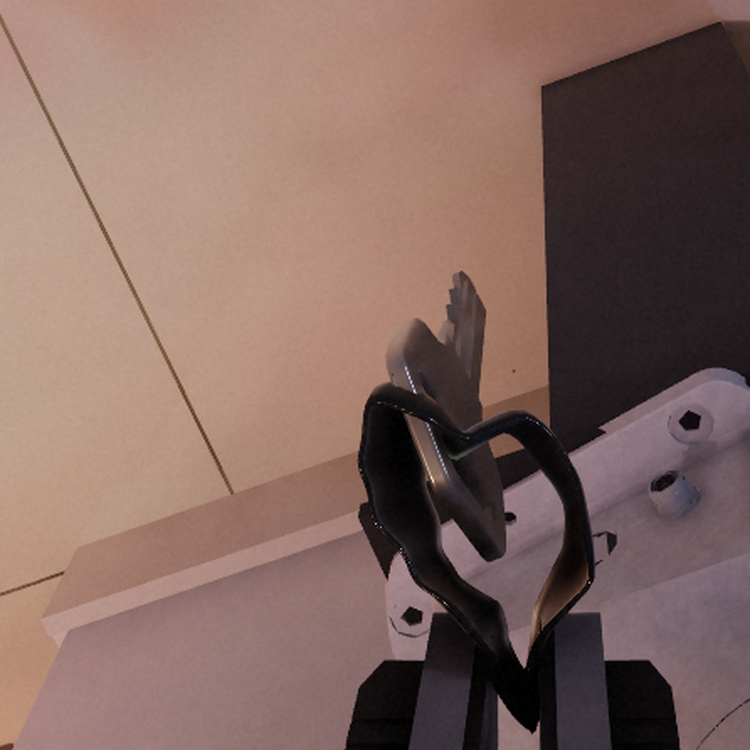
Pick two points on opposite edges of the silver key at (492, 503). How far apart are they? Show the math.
Physical size ≈ 2.0 cm
Endpoints: (401, 554), (571, 460)
Size in the image = √((571 - 401)² + (554 - 460)²) = 194 px
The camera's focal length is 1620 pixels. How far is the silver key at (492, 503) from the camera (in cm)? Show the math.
Depth = focal length · physical size / size in the image = 1620 · 2.0 / 194 = 16.7 cm
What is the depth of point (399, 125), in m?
1.206
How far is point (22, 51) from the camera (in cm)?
118.3
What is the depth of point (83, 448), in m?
1.286
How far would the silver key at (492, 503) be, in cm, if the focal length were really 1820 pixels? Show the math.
Depth = focal length · physical size / size in the image = 1820 · 2.0 / 194 = 18.8 cm
